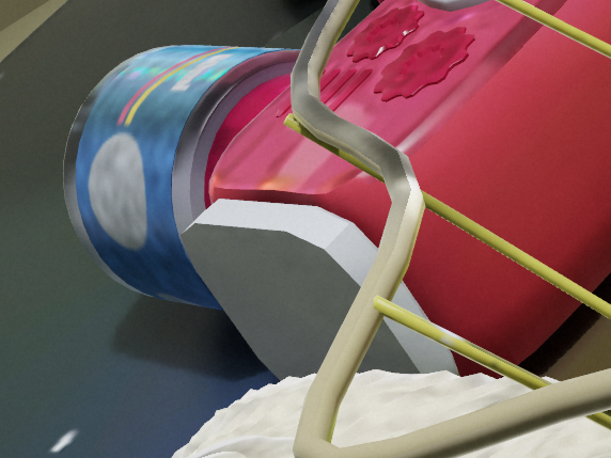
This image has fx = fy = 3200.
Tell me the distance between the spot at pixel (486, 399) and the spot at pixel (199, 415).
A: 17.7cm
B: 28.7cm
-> A: 17.7cm
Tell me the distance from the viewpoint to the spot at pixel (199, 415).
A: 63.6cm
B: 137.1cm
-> A: 63.6cm
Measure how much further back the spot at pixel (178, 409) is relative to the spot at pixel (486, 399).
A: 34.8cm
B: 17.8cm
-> B: 17.8cm
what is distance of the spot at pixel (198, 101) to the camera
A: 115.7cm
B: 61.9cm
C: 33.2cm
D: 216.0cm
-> B: 61.9cm
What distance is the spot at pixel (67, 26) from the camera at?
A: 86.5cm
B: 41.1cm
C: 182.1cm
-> A: 86.5cm
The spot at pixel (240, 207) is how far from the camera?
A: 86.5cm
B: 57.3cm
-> B: 57.3cm
